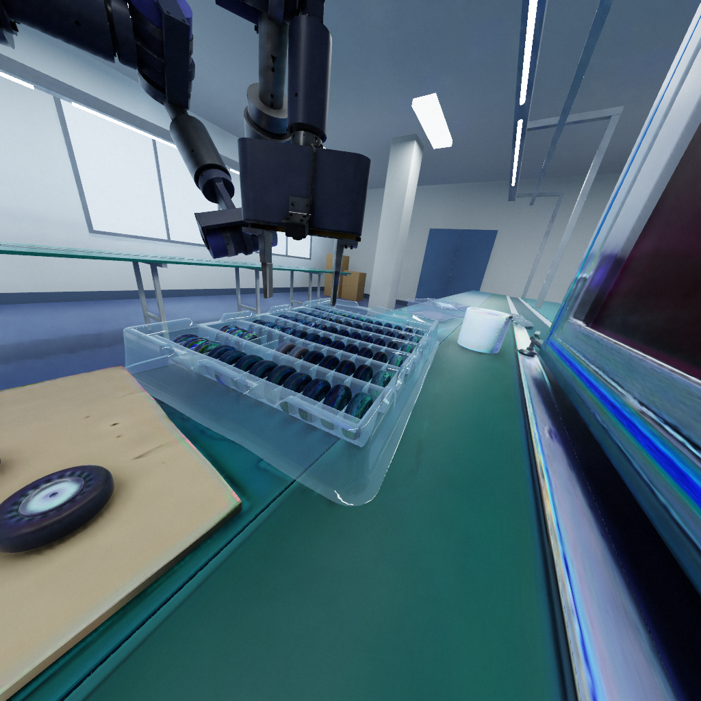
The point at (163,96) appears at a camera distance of 49.9 cm.
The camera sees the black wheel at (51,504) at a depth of 12.0 cm.
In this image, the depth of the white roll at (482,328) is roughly 51.7 cm.
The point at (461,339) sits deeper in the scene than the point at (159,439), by 38.2 cm.
